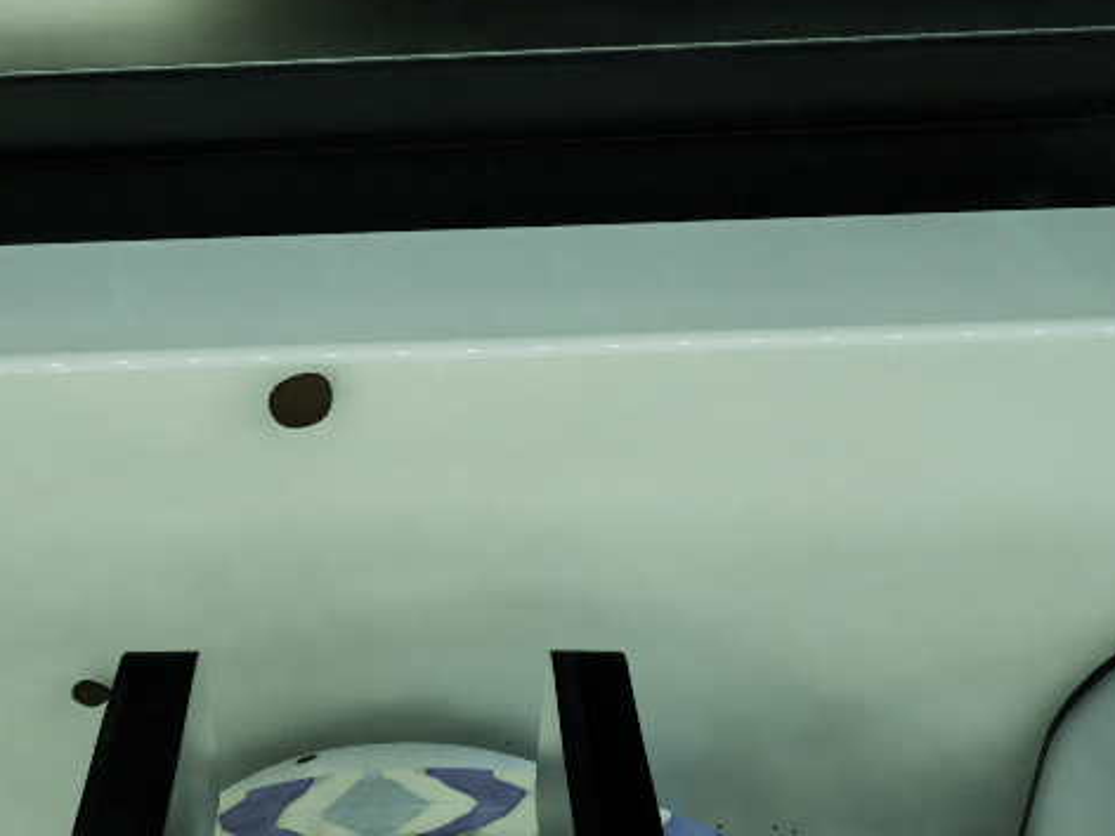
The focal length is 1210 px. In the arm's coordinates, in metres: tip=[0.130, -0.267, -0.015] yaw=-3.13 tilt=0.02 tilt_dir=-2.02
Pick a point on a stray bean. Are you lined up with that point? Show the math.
Stray bean: pixel (313, 393)
Spot straight below the gripper: (375, 350)
Gap right in the image: about -0.009 m
Gap up in the image: about -0.005 m
Image right, in the arm's axes = (cos(yaw), sin(yaw)) = (cos(-3.13), sin(-3.13)) = (-1.000, -0.012)
Image up, in the arm's axes = (-sin(yaw), cos(yaw)) = (0.012, -1.000)
Move = gap right * image right + gap up * image up = -0.009 * (-1.000, -0.012) + (-0.005) * (0.012, -1.000) = (0.009, 0.005) m
Goal = tip + move = (0.130, -0.267) + (0.009, 0.005) = (0.139, -0.262) m
Length of the move = sqrt(0.009^2 + 0.005^2) = 0.010 m
Lined up (within 0.02 m)? 0.010 < 0.02, so yes
